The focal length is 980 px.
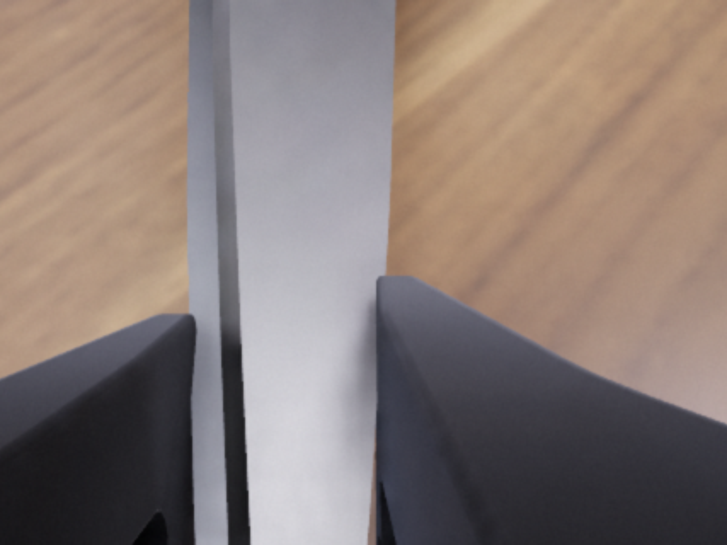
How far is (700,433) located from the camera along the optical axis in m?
0.028

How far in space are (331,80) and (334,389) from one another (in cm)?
2.5

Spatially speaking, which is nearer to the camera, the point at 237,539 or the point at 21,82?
the point at 237,539

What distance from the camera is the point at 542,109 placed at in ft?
0.508

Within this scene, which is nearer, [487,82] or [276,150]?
[276,150]

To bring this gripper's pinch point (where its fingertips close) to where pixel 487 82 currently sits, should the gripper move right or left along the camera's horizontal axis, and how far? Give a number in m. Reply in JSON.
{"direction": "right", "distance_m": 0.025}

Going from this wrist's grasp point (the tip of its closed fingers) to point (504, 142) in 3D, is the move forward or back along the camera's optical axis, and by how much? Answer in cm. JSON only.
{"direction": "forward", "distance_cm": 8.0}

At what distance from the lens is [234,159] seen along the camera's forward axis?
0.240ft

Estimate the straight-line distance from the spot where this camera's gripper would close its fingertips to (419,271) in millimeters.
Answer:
73

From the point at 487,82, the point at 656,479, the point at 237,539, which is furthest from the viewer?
the point at 487,82

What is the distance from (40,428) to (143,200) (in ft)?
0.372

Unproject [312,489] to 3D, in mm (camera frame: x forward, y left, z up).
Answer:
(64, 3, -14)

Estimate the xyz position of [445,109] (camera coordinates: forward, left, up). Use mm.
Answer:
(155, -13, 26)

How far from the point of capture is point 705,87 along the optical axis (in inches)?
6.15

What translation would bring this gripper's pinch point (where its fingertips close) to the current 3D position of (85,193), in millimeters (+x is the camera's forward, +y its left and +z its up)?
(78, 37, 19)

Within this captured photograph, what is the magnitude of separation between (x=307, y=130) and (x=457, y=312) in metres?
0.029

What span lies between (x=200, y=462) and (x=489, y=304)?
82 millimetres

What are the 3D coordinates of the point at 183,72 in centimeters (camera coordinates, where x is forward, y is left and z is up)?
(15.9, 2.9, 3.2)

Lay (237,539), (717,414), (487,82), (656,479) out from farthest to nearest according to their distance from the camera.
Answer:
(487,82) → (717,414) → (237,539) → (656,479)

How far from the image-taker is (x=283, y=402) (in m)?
0.066

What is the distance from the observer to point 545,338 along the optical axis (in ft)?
0.458

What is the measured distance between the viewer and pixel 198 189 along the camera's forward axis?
0.243 feet

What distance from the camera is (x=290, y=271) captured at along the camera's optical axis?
7.0 centimetres

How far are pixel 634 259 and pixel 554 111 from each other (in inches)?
1.08

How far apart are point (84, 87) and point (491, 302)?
0.073m

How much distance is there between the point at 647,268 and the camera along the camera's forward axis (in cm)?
14.4

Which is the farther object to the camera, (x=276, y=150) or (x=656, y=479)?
(x=276, y=150)
